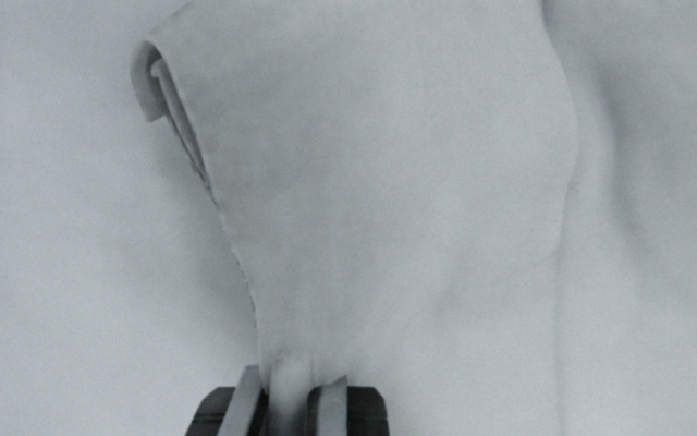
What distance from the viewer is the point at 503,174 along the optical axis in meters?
0.146

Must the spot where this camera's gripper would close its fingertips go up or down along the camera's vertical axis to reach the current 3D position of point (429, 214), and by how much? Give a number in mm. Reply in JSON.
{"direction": "up", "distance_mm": 40}

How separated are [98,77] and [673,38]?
0.138 meters

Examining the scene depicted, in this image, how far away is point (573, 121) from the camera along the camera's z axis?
0.148 metres

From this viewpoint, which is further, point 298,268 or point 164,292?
point 164,292

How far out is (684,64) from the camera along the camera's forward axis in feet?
0.467

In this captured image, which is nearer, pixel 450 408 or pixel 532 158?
pixel 532 158

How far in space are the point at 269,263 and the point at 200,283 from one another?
0.324 ft

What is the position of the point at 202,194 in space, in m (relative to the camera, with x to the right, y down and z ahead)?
(-0.041, -0.007, 0.193)

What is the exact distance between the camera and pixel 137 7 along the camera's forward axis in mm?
172

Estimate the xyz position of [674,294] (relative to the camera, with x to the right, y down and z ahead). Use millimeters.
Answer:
(84, 20, 178)

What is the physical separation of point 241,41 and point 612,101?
0.311 feet

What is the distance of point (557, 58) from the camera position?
147 mm

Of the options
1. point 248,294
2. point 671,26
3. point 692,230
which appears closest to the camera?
point 671,26

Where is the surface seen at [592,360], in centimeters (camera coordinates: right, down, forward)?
(6.7, 3.9, 18.8)

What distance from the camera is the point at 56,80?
0.593ft

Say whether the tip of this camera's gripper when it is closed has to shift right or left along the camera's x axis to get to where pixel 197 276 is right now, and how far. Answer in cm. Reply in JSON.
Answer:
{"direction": "left", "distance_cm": 3.5}

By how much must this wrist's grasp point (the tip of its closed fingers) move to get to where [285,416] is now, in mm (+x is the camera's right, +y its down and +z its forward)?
(0, -5, -24)

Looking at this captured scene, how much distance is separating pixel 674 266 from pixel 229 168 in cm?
12.3

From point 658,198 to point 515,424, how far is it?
0.071 m

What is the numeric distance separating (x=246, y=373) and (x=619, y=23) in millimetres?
106

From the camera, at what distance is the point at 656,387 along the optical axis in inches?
7.51

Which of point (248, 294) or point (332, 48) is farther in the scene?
point (248, 294)

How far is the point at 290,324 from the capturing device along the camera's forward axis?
4.71 inches

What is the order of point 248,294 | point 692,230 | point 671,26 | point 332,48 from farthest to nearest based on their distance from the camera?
point 248,294, point 692,230, point 671,26, point 332,48

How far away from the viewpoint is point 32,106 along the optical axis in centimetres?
18.4

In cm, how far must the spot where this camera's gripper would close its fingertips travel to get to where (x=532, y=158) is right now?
7.2
